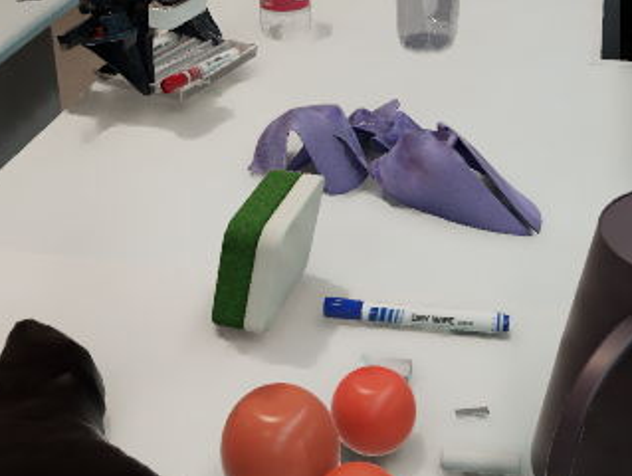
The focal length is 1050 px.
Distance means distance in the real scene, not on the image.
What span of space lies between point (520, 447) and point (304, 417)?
0.522ft

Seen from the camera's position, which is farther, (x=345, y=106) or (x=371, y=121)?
(x=345, y=106)

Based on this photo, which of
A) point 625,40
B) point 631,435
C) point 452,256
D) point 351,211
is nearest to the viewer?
point 631,435

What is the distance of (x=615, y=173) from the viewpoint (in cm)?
97.2

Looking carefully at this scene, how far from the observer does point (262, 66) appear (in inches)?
48.33

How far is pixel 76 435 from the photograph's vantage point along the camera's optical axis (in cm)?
59.9

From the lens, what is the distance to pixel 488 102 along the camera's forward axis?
1120 millimetres

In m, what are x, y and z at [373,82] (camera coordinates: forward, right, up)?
(1.177, 0.064, 0.174)

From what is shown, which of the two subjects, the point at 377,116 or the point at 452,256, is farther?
the point at 377,116

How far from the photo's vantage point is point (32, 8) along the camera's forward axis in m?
1.42

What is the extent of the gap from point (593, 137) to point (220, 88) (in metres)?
0.41

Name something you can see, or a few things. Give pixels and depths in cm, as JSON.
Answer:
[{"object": "purple cloth", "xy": [450, 187], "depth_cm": 89.4}, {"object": "green sponge", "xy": [240, 298], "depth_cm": 75.1}, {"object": "toy tomato", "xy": [262, 441], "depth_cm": 57.6}]

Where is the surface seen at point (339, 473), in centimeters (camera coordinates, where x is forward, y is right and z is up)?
(57.0, 1.3, -12.8)

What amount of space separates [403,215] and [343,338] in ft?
0.61

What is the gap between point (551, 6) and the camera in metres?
1.38

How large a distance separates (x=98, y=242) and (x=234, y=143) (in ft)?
0.70

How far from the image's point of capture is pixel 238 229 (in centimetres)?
72.7

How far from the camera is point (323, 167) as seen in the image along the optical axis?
0.95 m
